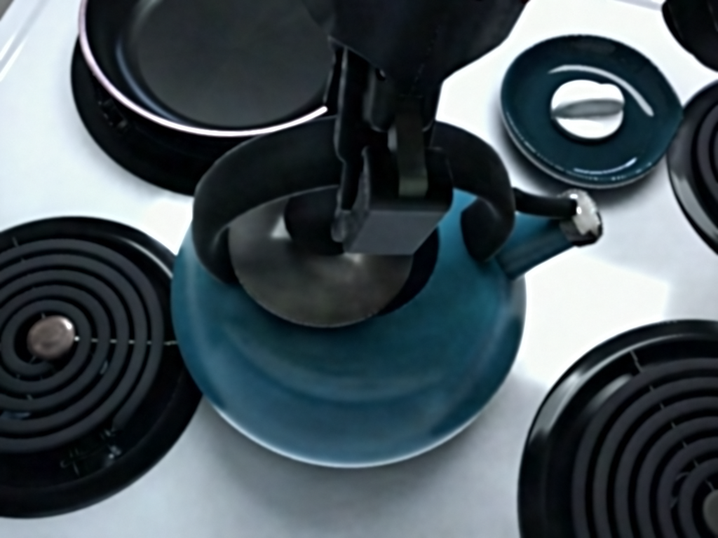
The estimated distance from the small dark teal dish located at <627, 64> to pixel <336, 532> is 15.4 inches.
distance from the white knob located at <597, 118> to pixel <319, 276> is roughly 11.0 inches
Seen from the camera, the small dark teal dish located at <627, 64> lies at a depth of 22.5 inches.
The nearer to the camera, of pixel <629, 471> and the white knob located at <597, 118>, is pixel <629, 471>.
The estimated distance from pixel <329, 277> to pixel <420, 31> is 7.0 inches.
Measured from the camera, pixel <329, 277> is 14.7 inches away.
